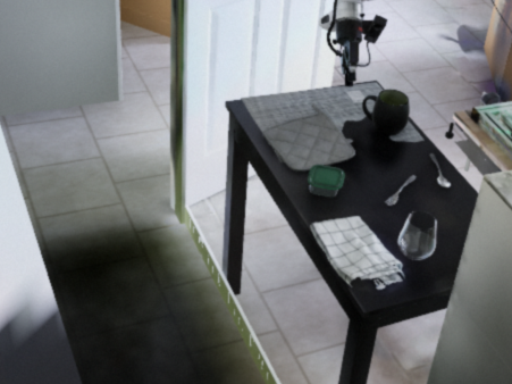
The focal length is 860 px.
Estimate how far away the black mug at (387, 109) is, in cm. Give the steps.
True size ≈ 13.1 cm
Edges: (381, 92), (396, 135)
Size in pixels = √((396 − 381)² + (135 − 92)²) = 46 px
Depth = focal length × true size ÷ size in pixels = 860 × 13.1 ÷ 46 = 244.9 cm
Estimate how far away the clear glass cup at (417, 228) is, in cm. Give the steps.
True size ≈ 11.7 cm
Edges: (416, 260), (419, 211)
Size in pixels = √((419 − 416)² + (260 − 211)²) = 49 px
Depth = focal length × true size ÷ size in pixels = 860 × 11.7 ÷ 49 = 205.3 cm
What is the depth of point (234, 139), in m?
2.527
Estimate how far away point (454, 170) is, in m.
2.398
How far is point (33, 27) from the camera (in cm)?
337.3
